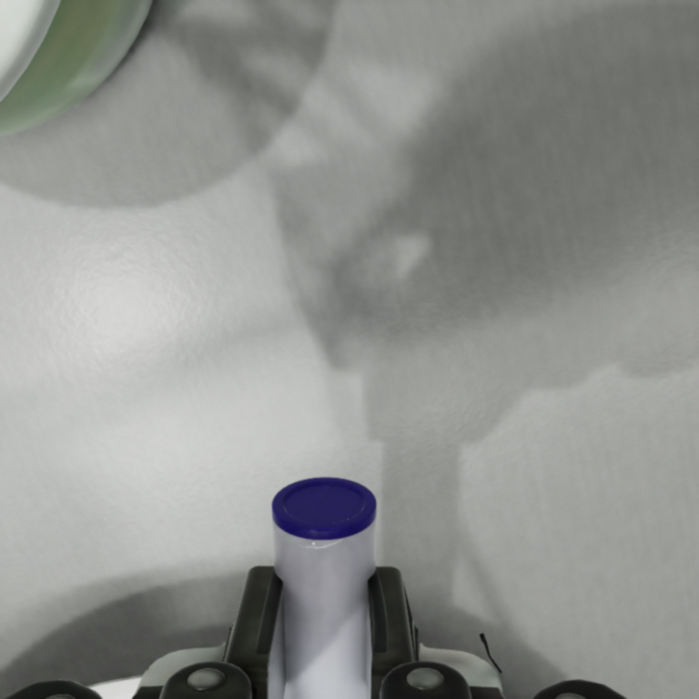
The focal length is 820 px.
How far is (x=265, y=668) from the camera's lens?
11.9 centimetres

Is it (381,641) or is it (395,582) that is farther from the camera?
(395,582)

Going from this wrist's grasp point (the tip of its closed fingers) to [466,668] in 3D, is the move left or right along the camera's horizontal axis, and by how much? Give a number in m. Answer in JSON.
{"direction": "right", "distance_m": 0.022}

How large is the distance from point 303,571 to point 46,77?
97 mm

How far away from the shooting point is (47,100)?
0.517ft

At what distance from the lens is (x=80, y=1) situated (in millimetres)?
134

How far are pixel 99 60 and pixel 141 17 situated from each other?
0.02 metres

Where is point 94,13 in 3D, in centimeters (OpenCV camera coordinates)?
(-4.5, -5.9, 14.3)

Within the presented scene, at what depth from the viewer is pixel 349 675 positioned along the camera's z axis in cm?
15.0

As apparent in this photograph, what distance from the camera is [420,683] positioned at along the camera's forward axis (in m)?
0.11

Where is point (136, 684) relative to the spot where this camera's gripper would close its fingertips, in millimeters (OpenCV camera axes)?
(-47, 31, 43)

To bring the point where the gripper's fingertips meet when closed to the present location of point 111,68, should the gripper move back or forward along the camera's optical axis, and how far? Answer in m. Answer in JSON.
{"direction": "forward", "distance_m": 0.019}

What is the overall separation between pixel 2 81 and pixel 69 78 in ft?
0.13

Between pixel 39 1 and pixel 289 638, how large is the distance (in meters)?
0.11

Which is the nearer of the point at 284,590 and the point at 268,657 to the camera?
the point at 268,657

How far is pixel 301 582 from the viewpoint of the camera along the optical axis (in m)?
0.14

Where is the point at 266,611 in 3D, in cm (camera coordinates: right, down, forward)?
(-1.4, 4.3, 13.4)

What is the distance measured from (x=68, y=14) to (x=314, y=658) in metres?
0.12

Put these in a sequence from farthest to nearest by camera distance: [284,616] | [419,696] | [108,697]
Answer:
[108,697] → [284,616] → [419,696]

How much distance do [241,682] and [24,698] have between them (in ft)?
0.09

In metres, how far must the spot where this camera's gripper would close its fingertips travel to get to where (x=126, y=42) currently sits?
0.12

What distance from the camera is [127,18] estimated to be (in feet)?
0.54

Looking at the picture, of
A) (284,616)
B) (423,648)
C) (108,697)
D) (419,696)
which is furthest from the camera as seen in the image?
(108,697)

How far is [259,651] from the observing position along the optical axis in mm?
122

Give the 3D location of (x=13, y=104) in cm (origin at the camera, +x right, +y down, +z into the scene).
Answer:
(-5.8, -4.2, 14.2)

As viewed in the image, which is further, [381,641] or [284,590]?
[284,590]

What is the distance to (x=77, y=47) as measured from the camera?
146 millimetres
